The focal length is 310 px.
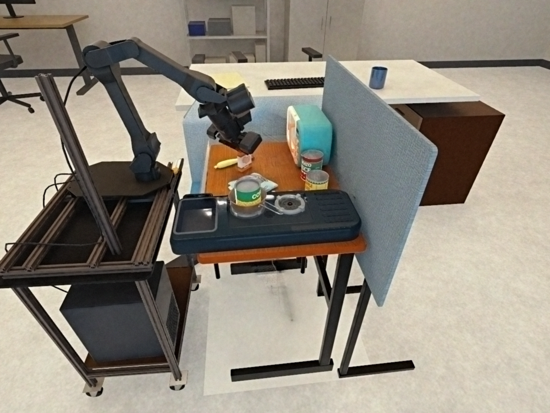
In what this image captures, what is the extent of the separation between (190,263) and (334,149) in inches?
31.57

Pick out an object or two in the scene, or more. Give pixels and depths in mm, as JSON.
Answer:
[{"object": "computer keyboard", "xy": [271, 84], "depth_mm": 1637}, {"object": "dark blue mug", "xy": [380, 81], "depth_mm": 1614}]

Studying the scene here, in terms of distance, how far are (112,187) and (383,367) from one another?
3.763 feet

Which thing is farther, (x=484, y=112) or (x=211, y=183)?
(x=484, y=112)

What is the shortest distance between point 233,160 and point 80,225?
492mm

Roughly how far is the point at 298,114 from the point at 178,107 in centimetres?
68.2

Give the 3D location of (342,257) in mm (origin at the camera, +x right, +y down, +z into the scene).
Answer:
(175, 132, 819)

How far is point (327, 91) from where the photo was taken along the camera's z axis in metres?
1.061

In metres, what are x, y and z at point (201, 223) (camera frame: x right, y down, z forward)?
(-0.191, 0.045, 0.816)

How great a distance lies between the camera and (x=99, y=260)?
2.459 ft

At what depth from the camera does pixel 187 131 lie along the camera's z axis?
123.3 cm

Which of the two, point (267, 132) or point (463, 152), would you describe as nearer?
point (267, 132)

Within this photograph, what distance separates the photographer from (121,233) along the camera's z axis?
0.860 m

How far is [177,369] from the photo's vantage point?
106.3 cm

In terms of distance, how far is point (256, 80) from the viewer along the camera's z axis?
5.762 ft

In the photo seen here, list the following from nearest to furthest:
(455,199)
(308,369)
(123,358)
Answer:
(123,358)
(308,369)
(455,199)

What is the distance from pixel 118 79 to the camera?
78.6 cm

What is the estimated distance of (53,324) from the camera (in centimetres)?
87.6
